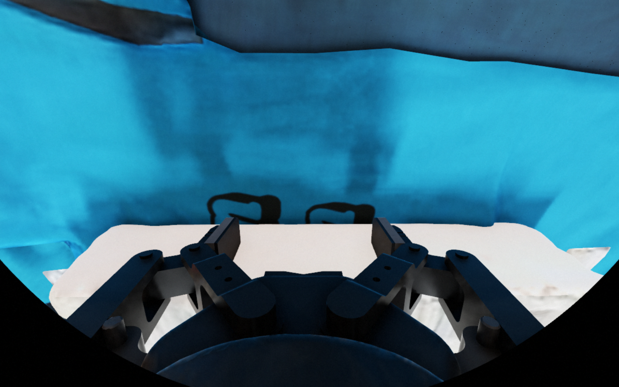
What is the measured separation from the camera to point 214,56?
133mm

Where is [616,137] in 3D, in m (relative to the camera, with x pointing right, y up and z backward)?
(0.190, 0.035, -0.154)

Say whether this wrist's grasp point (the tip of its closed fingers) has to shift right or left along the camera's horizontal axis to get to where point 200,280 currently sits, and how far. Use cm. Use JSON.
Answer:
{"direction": "left", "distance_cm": 3.7}

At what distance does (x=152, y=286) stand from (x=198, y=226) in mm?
75

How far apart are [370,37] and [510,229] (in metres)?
0.159

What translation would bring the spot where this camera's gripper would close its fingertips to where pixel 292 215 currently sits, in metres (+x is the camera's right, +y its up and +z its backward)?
(-0.010, 0.007, -0.018)

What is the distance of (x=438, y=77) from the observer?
0.138 meters

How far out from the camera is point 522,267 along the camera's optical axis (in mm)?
137

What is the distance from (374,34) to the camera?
13.3 centimetres

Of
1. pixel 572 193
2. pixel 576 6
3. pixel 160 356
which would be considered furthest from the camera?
pixel 572 193

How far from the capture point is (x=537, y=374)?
0.013 metres

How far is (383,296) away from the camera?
74 mm

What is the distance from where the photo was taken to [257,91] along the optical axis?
0.467 ft

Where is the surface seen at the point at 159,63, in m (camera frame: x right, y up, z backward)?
(-0.081, 0.070, -0.134)

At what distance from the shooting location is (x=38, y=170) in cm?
15.7

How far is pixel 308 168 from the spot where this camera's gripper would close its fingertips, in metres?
0.040

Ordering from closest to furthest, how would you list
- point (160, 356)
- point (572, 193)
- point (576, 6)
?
point (160, 356)
point (576, 6)
point (572, 193)

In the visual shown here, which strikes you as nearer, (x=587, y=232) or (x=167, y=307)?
(x=167, y=307)

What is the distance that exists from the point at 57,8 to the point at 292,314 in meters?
0.172

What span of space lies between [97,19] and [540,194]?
28.7cm

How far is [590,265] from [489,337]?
0.154m

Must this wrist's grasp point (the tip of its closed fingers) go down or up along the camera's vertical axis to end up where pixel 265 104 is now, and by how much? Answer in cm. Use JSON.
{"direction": "up", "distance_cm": 7.5}

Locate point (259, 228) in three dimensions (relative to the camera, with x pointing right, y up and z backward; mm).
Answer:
(-36, -25, -177)

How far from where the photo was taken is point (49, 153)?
0.507 ft

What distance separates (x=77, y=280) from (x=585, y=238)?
1.139ft

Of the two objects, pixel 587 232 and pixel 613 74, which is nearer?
pixel 613 74
